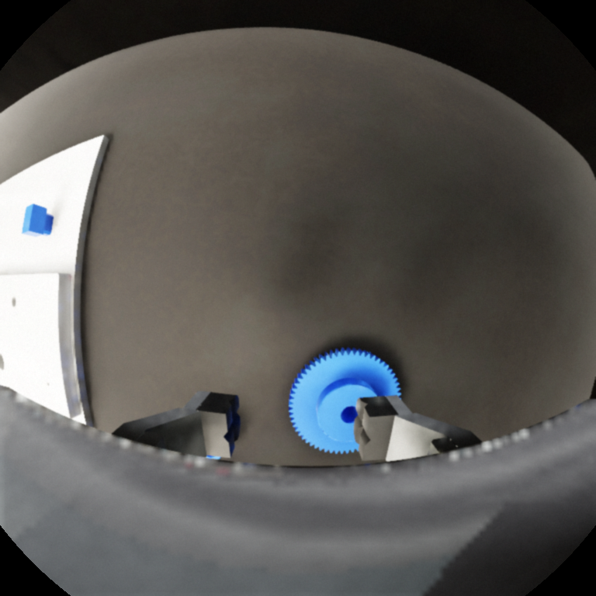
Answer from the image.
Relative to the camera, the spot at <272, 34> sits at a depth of 14.0cm.
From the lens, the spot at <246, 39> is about 14.1cm away.
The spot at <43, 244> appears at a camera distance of 13.3cm.
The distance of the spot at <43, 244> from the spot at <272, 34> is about 26.2cm.
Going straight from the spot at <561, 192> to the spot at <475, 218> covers 14.1cm.
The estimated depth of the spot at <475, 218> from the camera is 13.9cm.
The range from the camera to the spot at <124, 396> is 14.0cm.
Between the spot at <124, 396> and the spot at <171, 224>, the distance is 11.9cm.
